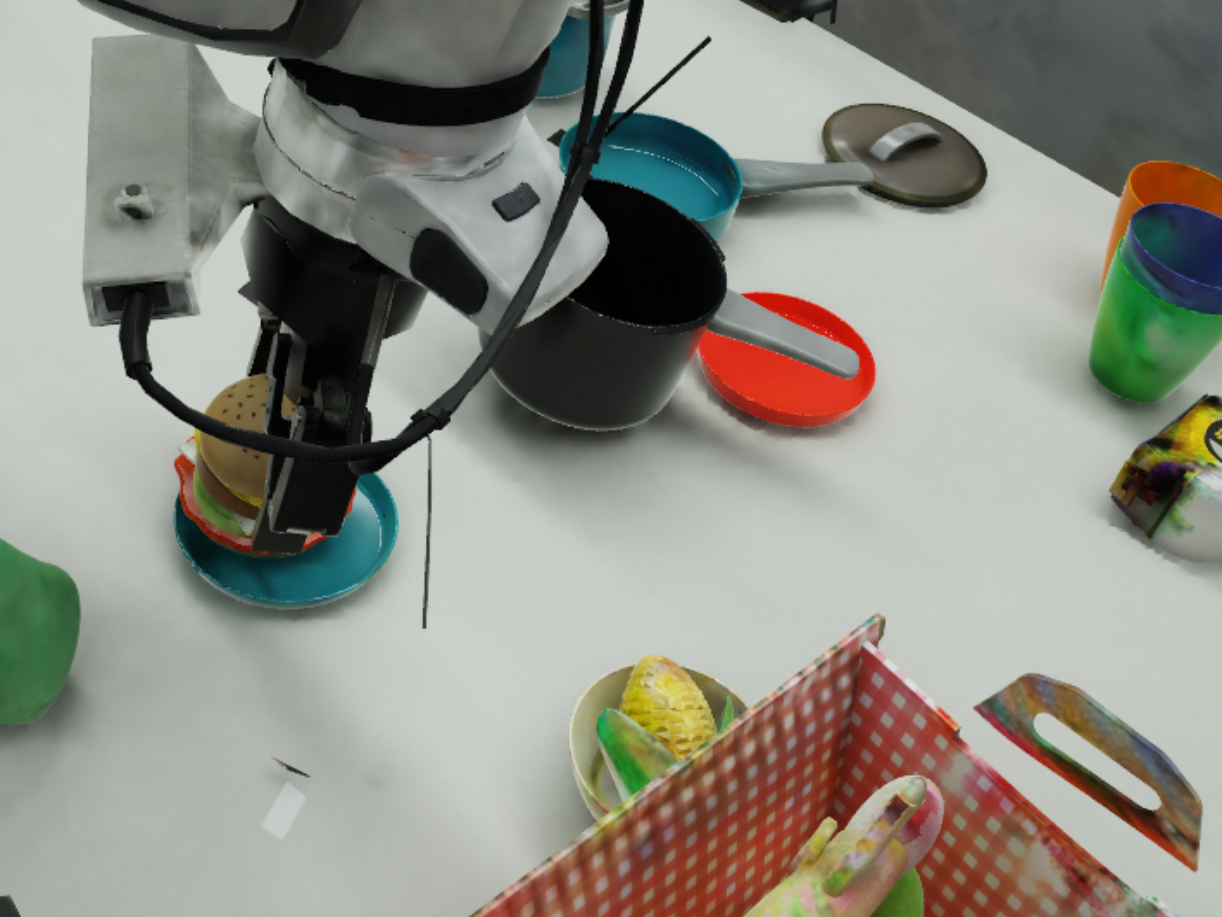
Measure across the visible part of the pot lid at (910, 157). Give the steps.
Physical size: about 11.3 cm
Edge pixels: (821, 128), (985, 182)
Size in the image = sqrt((985 - 821)^2 + (182 - 128)^2) = 173 px
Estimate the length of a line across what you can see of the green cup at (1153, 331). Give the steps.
Physical size: about 6.4 cm
Edge pixels: (1099, 305), (1206, 357)
Size in the image = sqrt((1206 - 1099)^2 + (357 - 305)^2) = 119 px
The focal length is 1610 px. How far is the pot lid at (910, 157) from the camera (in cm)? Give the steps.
Distance = focal length * physical size / size in the image = 1610 * 11.3 / 173 = 105.2 cm
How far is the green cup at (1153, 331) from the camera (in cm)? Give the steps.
Distance = focal length * physical size / size in the image = 1610 * 6.4 / 119 = 86.6 cm
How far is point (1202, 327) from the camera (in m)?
0.865
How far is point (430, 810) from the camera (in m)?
0.635
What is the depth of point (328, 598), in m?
0.692
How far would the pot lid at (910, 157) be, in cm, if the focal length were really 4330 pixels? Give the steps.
Distance = focal length * physical size / size in the image = 4330 * 11.3 / 173 = 282.8 cm
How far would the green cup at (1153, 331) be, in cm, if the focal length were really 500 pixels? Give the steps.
Distance = focal length * physical size / size in the image = 500 * 6.4 / 119 = 26.9 cm
